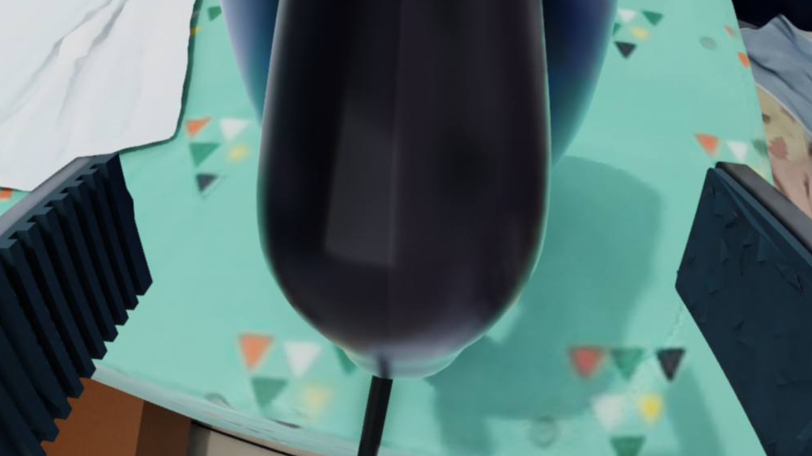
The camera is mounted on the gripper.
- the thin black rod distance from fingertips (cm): 15.7
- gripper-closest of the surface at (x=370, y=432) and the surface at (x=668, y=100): surface at (x=370, y=432)
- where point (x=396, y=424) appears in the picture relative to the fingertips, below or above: below
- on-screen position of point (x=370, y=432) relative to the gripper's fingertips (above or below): below
